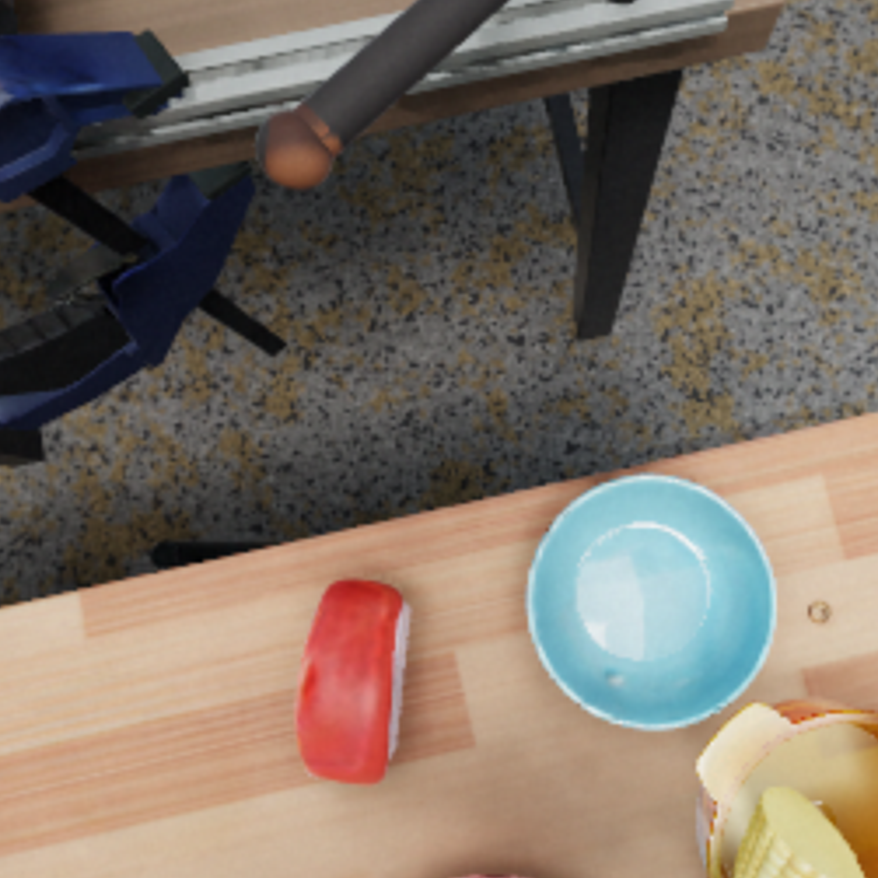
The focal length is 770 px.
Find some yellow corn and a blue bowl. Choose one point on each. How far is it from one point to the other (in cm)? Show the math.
Yellow corn: at (788, 837), depth ≈ 21.2 cm
Blue bowl: at (690, 631), depth ≈ 24.5 cm
Difference in the image plane ≈ 5.4 cm
Depth difference = 24.5 − 21.2 = 3.3 cm
Total distance = √(difference in the image plane² + depth difference²) = √(5.4² + 3.3²) = 6.3 cm
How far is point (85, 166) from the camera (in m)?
0.271
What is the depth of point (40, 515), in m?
0.780
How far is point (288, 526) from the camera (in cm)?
78.0
